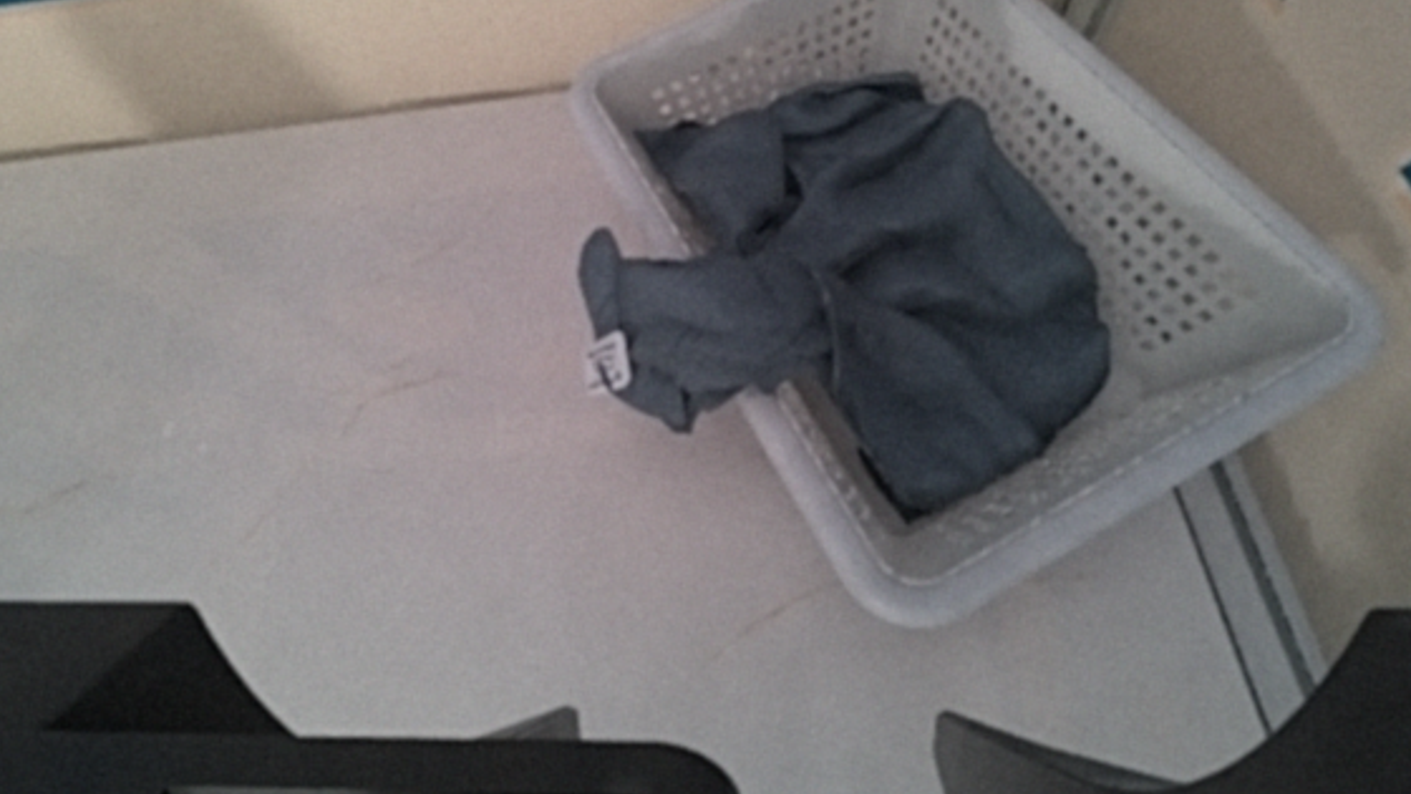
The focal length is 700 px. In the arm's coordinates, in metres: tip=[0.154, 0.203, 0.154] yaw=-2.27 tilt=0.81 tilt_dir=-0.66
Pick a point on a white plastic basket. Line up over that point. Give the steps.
White plastic basket: at (1233, 389)
Going straight down, the gripper lands at: (770, 692)
Error right in the image: about 0.200 m
Error up in the image: about 0.118 m
Image right, in the arm's axes = (cos(yaw), sin(yaw)) = (cos(-2.27), sin(-2.27)) = (-0.644, -0.765)
Image up, in the arm's axes = (-sin(yaw), cos(yaw)) = (0.765, -0.644)
Move = error right * image right + error up * image up = 0.200 * (-0.644, -0.765) + 0.118 * (0.765, -0.644) = (-0.039, -0.229) m
Target = tip + move = (0.154, 0.203) + (-0.039, -0.229) = (0.115, -0.026) m
Distance to move = sqrt((-0.039)^2 + (-0.229)^2) = 0.232 m
Already lined up (within 0.02 m)? 0.232 >= 0.02, so no
